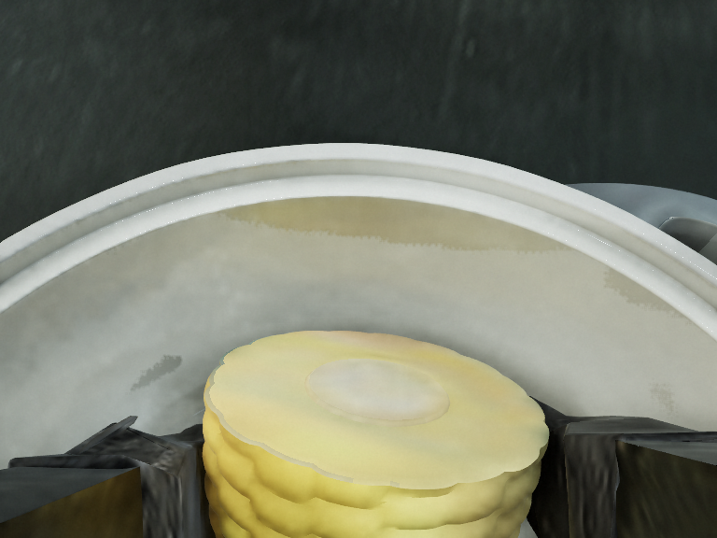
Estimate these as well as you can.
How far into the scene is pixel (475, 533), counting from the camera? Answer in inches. approx. 2.7 in
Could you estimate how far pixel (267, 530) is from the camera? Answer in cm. approx. 6.9 cm
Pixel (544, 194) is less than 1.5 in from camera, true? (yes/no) no
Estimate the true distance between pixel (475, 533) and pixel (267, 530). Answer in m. approx. 0.020 m
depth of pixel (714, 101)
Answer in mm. approx. 196 mm
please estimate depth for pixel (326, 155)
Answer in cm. approx. 7.8 cm
